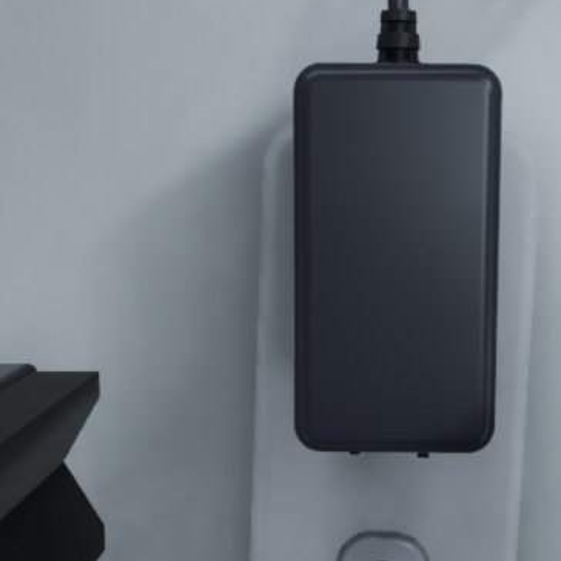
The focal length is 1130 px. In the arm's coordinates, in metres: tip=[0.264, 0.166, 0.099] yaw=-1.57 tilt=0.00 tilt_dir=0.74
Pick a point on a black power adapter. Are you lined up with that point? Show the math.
Black power adapter: at (415, 273)
Going straight down, the gripper lands at: (385, 407)
Error right in the image ≈ 0.004 m
Error up in the image ≈ 0.019 m
Image right, in the arm's axes = (cos(yaw), sin(yaw)) = (cos(-1.57), sin(-1.57)) = (0.001, -1.000)
Image up, in the arm's axes = (-sin(yaw), cos(yaw)) = (1.000, 0.001)
Move = error right · image right + error up · image up = 0.004 · (0.001, -1.000) + 0.019 · (1.000, 0.001) = (0.019, -0.004) m
Goal = tip + move = (0.264, 0.166) + (0.019, -0.004) = (0.283, 0.162) m
Length of the move = √(0.019² + (-0.004)²) = 0.019 m
Lined up (within 0.02 m)? 0.019 < 0.02, so yes
